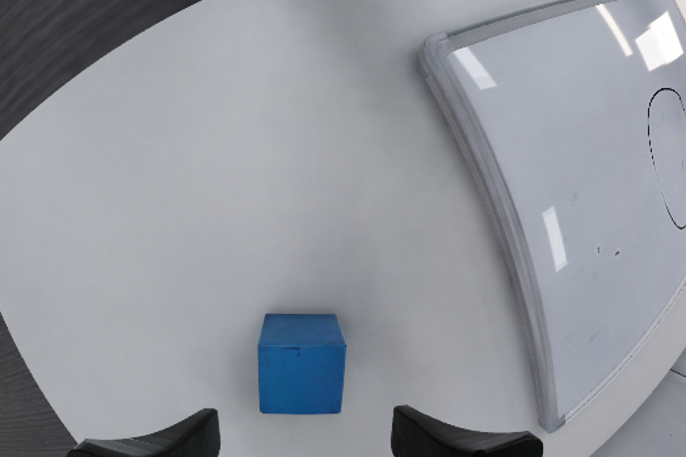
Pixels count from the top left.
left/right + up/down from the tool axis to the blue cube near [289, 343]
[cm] Move the gripper 0.9 centimetres to the left and 3.0 centimetres up.
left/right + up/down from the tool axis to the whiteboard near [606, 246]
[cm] Move the gripper 27.1 centimetres to the right and 7.4 centimetres up.
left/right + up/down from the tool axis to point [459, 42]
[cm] Move the gripper 11.3 centimetres to the right and 22.5 centimetres up.
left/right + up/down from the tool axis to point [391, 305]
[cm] Move the gripper 6.2 centimetres to the right and 4.3 centimetres up.
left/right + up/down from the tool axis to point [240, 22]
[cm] Move the gripper 4.6 centimetres to the left and 24.3 centimetres up.
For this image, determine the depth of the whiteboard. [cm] I'd estimate 19.7 centimetres.
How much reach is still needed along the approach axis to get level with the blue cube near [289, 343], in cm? Looks like 4.7 centimetres.
